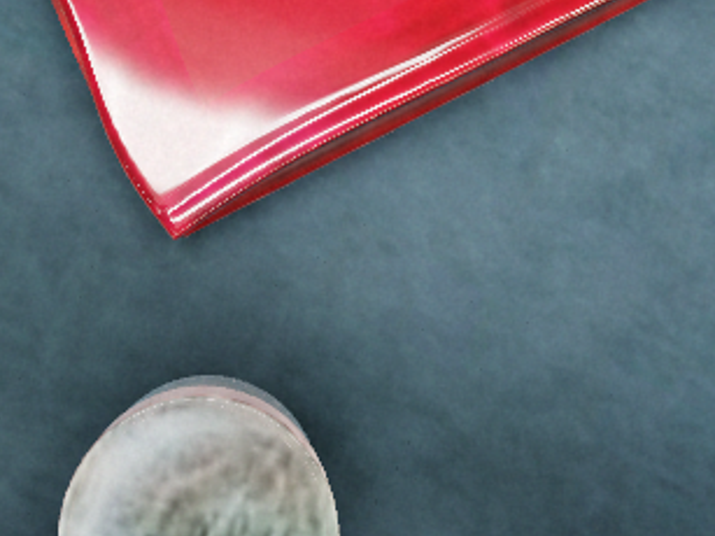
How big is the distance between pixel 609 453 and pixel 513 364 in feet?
0.111

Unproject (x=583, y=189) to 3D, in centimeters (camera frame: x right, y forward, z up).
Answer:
(6.1, 20.7, 2.2)

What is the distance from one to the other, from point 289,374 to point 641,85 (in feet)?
0.418

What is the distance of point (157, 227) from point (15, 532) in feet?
0.287

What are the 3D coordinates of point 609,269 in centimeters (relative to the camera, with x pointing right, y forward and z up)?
(6.7, 20.8, 0.1)

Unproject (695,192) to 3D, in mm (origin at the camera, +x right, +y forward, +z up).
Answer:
(92, 212, 22)

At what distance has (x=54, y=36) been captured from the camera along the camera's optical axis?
0.605 ft

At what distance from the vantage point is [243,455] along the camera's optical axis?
0.509 feet

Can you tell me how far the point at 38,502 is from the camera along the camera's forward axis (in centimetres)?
18.3

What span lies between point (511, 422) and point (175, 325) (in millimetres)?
93

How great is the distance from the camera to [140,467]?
0.497 feet

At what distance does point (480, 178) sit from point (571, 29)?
0.154 feet

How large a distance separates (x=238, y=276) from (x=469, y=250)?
0.208ft

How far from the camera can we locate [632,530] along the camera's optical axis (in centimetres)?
20.8

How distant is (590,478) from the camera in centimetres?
20.6

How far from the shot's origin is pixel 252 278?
19.3 cm

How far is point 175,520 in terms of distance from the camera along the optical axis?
0.153 metres

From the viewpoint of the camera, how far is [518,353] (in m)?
0.204
